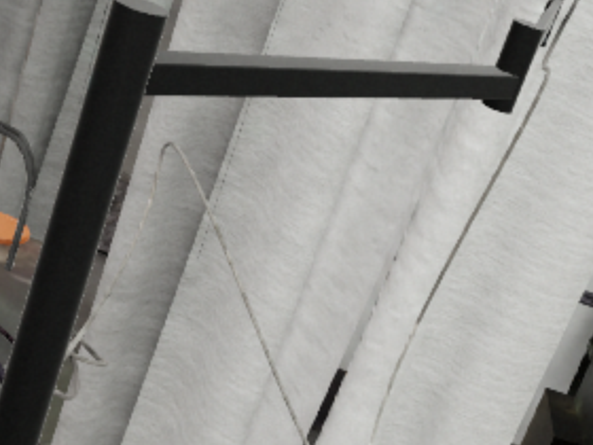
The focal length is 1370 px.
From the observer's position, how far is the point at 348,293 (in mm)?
1651

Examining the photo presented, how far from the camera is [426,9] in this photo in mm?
1560

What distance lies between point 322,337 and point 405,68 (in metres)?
0.75

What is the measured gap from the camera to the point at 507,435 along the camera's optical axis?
1.74 meters

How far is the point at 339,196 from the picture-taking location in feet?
5.34

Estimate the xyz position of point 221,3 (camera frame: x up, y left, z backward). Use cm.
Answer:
(26.6, 9.1, -166.6)

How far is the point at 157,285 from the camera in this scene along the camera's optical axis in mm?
1844

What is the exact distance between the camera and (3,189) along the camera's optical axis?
1784 mm

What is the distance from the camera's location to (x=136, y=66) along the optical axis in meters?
0.76

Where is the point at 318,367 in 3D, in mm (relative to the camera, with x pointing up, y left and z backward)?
(-177, -27, -1672)

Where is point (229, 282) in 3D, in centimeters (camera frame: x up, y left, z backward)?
(-7.8, 8.6, -177.8)

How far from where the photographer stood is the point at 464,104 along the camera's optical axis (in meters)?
1.51

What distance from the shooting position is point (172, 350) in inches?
72.87
